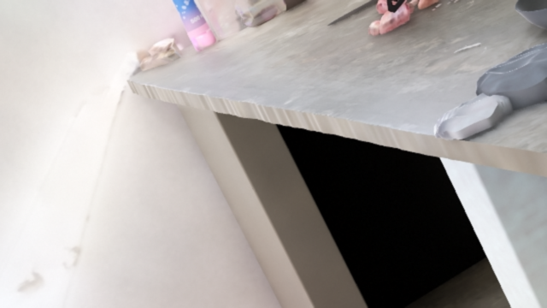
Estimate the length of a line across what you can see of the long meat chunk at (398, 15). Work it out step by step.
Physical size ~ 7.2 cm
Edges: (378, 26), (410, 10)
Size in pixels = sqrt((410 - 378)**2 + (26 - 10)**2) = 36 px
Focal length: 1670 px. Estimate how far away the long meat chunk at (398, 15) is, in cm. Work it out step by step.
Distance = focal length * physical size / size in pixels = 1670 * 7.2 / 36 = 334.0 cm
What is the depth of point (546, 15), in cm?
271.3
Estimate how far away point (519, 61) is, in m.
2.519
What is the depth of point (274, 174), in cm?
419.0
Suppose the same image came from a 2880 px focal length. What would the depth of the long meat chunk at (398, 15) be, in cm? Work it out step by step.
Distance = focal length * physical size / size in pixels = 2880 * 7.2 / 36 = 576.0 cm
